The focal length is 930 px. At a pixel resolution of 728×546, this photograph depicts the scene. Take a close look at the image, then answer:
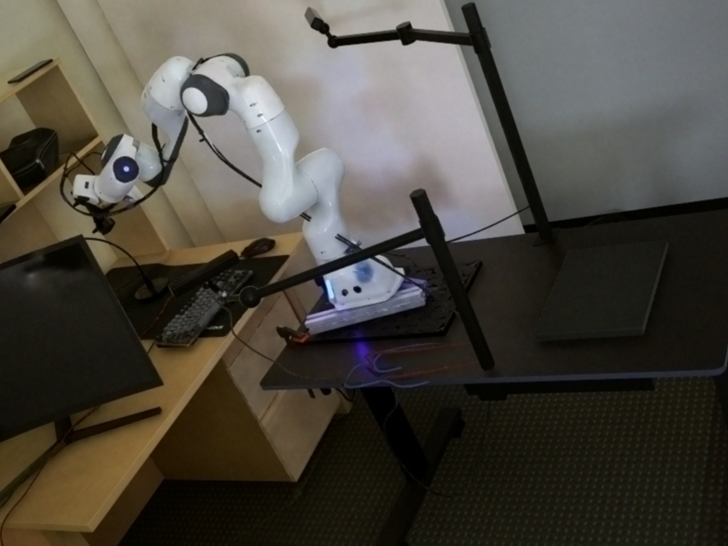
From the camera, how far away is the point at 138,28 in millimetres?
3250

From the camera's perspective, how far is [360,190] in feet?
10.84

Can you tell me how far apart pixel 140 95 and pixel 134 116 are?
0.11 meters

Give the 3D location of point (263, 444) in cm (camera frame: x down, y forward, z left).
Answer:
(56.3, 307.7, 33.1)

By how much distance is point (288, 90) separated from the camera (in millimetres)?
3162

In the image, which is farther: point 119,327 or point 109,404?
point 109,404

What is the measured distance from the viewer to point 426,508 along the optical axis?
2891mm

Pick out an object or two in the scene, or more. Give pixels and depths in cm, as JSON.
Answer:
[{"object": "black monitor", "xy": [49, 343], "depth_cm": 230.7}, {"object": "black mic", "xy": [142, 297], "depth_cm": 305.9}]

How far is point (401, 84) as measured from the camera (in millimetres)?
2983

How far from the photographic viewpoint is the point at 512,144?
2.34m

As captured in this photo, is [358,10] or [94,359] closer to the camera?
[94,359]

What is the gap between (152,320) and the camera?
294.2 cm

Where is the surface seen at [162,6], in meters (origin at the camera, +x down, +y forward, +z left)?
(-0.898, 3.156, 0.677)

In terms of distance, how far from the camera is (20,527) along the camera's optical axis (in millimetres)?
2318

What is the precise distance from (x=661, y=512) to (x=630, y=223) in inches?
31.75

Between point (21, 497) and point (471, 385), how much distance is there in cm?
116.2

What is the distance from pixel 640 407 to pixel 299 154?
4.737 ft

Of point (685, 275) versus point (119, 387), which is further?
point (119, 387)
